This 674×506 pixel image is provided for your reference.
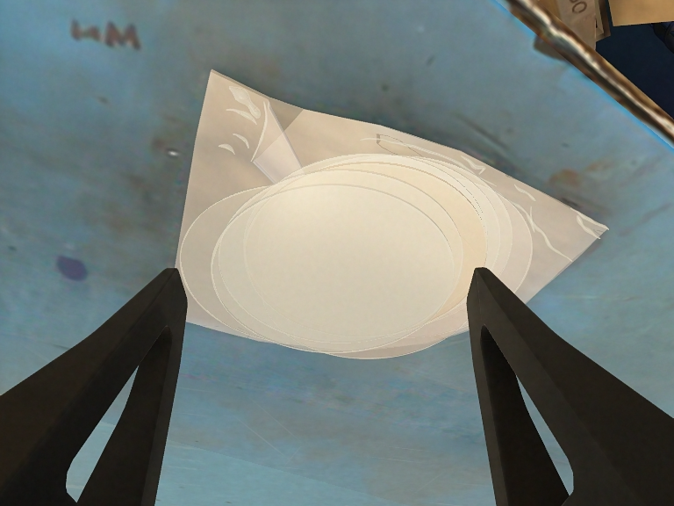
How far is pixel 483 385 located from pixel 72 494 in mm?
261

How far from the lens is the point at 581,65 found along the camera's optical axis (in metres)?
0.114

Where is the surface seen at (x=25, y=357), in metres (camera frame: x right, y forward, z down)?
(-0.117, 0.193, 0.039)

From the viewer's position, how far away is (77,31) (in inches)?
4.31

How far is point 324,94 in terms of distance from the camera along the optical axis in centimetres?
11.9

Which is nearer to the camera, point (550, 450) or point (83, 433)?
point (83, 433)

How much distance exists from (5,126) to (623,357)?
211mm

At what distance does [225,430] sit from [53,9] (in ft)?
0.595

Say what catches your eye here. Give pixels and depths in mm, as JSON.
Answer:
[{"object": "white disc", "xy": [369, 255], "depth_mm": 136}]

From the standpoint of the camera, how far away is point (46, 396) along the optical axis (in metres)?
0.084

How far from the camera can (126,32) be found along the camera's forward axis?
10.9 cm

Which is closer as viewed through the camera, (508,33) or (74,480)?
(508,33)

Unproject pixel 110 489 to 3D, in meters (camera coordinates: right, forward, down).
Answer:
(-0.050, 0.113, 0.052)

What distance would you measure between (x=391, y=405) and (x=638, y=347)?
0.096 m

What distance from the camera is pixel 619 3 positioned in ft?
0.829

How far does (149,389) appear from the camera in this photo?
12.2 cm

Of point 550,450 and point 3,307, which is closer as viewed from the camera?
point 3,307

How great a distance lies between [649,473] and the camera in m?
0.069
